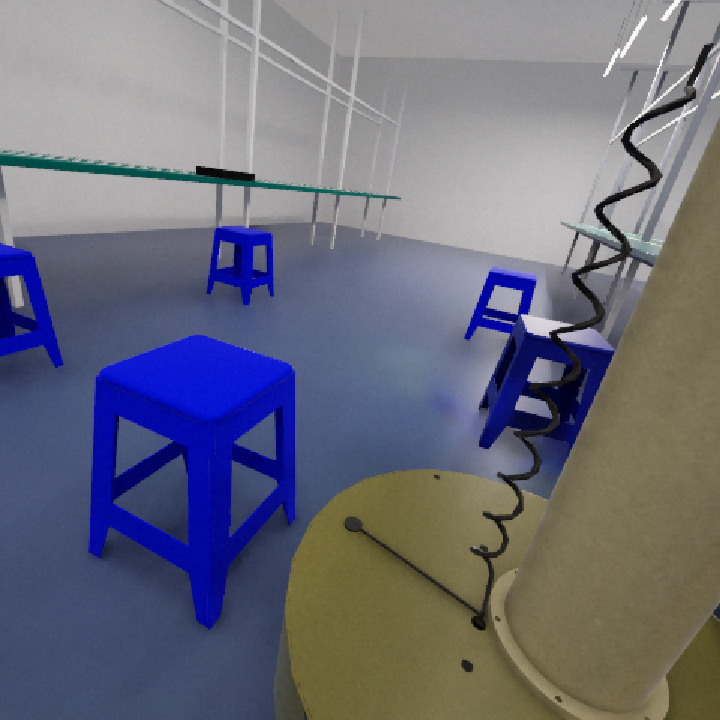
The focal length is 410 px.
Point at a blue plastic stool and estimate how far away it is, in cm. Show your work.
Location: (213, 374)
Edge pixels: (190, 581), (199, 334)
Size in pixels = sqrt((199 - 190)**2 + (581 - 334)**2) = 247 px
Real size ~ 50.2 cm
Depth = focal length * real size / size in pixels = 410 * 50.2 / 247 = 83.3 cm
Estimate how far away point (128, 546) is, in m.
0.939
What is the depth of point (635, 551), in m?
0.359
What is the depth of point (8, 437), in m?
1.227
